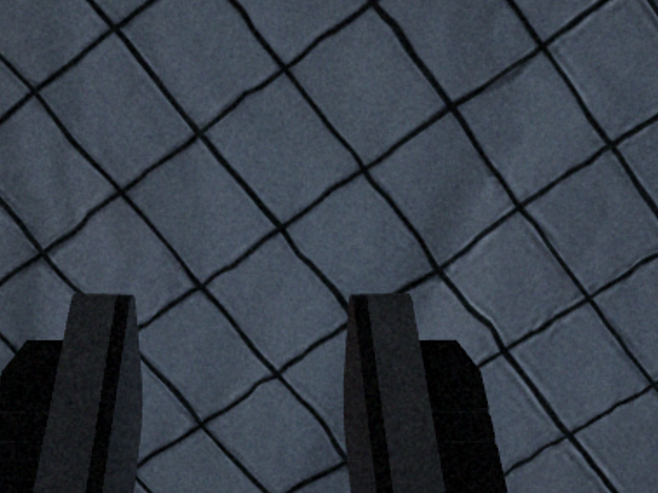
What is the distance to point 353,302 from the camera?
14.2cm

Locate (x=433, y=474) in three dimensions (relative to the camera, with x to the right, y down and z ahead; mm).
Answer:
(10, 22, 123)

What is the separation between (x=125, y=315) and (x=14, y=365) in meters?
0.013

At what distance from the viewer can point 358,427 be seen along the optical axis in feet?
0.454

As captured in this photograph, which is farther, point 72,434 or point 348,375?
point 348,375

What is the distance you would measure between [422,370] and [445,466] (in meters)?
0.010

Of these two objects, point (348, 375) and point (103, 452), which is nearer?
point (103, 452)

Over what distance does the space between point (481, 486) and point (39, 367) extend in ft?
0.162

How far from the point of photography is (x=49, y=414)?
12.7 centimetres

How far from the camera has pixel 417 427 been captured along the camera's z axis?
0.420ft

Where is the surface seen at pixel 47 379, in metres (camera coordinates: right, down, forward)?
(-0.031, 0.014, 0.136)

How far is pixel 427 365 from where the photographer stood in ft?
0.460

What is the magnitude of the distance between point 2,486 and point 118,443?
0.044 ft

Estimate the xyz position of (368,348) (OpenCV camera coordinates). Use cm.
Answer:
(0.4, 1.1, 13.6)

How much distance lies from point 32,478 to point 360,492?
3.5cm

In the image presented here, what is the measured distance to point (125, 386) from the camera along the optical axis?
138 millimetres

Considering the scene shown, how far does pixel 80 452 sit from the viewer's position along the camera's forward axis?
124 millimetres

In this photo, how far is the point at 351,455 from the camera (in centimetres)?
14.7

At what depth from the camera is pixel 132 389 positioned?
0.145 metres
